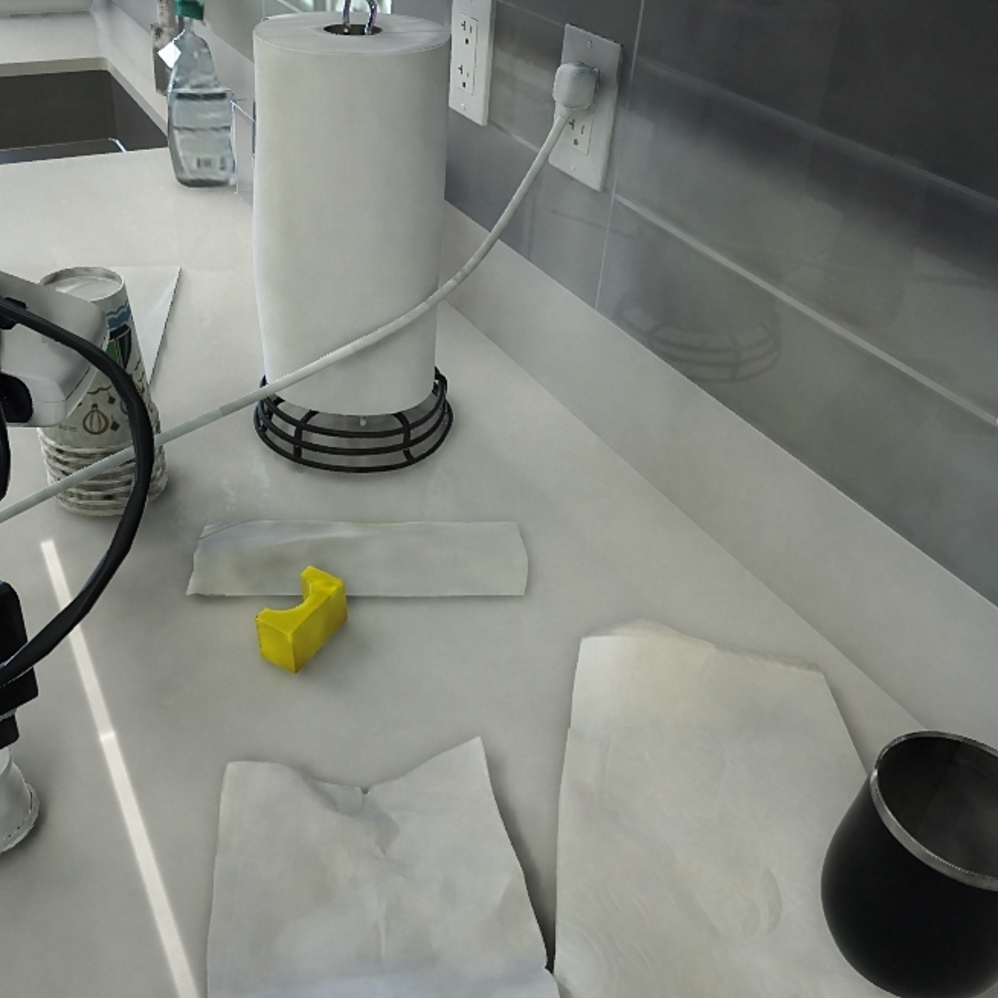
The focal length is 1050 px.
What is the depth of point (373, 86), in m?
0.698
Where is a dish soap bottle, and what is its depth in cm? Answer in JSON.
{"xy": [186, 131], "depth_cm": 132.8}
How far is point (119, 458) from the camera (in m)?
0.733
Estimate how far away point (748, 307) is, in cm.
71.4
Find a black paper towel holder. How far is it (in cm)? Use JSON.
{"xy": [438, 388], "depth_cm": 92.6}
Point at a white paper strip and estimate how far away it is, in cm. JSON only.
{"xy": [418, 566], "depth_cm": 74.4}
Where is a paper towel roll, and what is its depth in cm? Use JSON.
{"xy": [327, 124], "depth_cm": 71.2}
